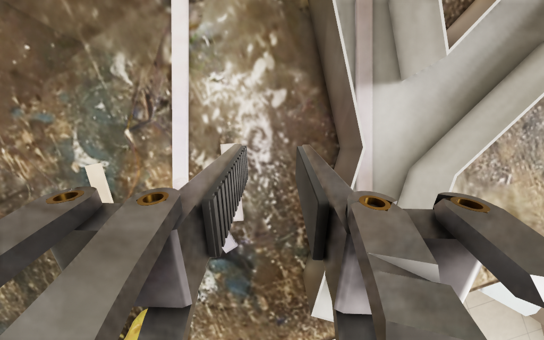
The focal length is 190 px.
- Depth to point (15, 126), please. [centimetres] Roughly is fine.
= 20
- When you look at this picture and think about how far things are from the camera, which would you say is nearer, point (71, 114) or point (308, 190)?
= point (308, 190)
- Depth to the white strip @ (182, 11), please. [centimetres] Roughly is fine.
= 18
- How far away from the viewer does point (44, 58) sit, in centimetres? Roughly is fine.
= 19
- the depth at point (102, 84), in centimetres? Roughly is fine.
= 19
- Report the depth value at point (246, 53). [centimetres] Roughly is fine.
= 19
- What's the depth to point (380, 158), in centimetres? Roughly is fine.
= 19
- Tell me how far it is between point (44, 58) and the white strip @ (182, 11). [centimetres] Roughly is fine.
= 15
